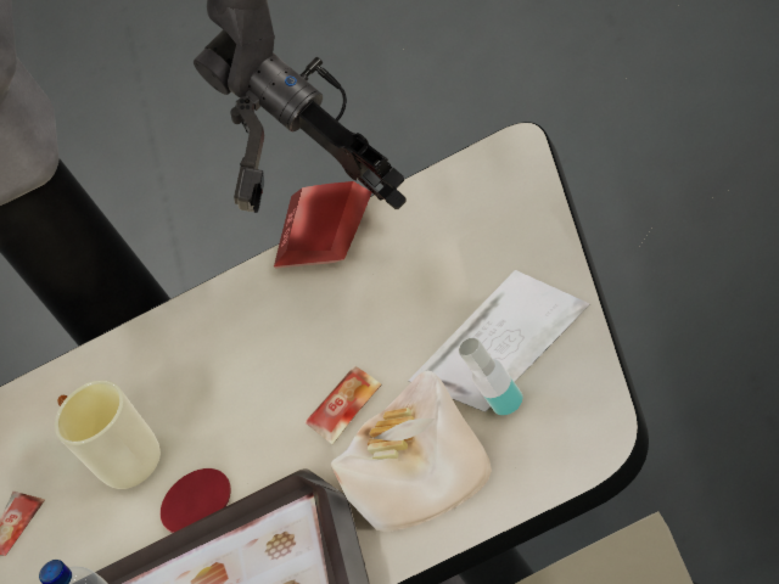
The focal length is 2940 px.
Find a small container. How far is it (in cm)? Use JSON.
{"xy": [485, 380], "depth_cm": 316.4}
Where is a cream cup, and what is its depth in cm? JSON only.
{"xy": [110, 414], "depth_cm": 342.0}
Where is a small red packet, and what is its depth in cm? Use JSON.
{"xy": [337, 410], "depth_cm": 331.7}
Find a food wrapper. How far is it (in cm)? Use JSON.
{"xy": [432, 489], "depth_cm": 315.5}
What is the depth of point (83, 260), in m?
3.623
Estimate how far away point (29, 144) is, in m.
3.469
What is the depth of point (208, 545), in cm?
327.9
